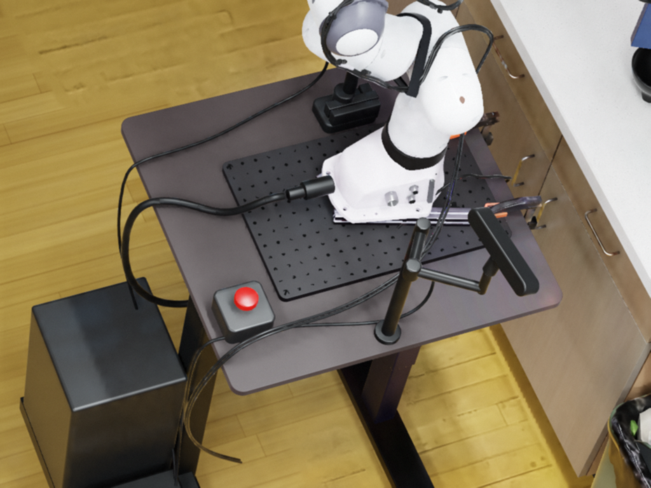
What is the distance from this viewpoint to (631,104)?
4696mm

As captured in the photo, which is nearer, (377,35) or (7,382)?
(377,35)

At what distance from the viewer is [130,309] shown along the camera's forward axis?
471.2cm

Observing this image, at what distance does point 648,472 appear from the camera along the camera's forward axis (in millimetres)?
4694

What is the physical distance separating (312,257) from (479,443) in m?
1.06

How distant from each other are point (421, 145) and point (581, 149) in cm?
49.6

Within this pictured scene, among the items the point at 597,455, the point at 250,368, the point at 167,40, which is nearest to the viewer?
the point at 250,368

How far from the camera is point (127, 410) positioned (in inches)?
183.39

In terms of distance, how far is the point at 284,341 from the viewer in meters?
4.24

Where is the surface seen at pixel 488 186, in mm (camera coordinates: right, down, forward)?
(299, -106, 4470)

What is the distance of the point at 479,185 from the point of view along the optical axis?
14.659ft

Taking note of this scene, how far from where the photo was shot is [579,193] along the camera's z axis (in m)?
4.75

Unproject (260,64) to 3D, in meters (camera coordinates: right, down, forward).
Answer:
(-0.151, -0.421, 5.702)

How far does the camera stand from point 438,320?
4311 millimetres

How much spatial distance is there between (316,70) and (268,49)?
0.410 feet

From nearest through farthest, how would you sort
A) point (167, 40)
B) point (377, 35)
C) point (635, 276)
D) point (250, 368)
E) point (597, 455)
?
point (377, 35), point (250, 368), point (635, 276), point (597, 455), point (167, 40)

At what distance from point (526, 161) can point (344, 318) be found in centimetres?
81.9

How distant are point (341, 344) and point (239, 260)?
241mm

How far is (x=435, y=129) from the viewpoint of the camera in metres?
4.09

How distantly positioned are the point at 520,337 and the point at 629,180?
706mm

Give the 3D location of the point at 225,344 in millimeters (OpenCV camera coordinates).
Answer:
(-174, 175, 4221)

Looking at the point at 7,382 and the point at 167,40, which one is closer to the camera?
the point at 7,382

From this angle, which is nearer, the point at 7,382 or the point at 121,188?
the point at 121,188
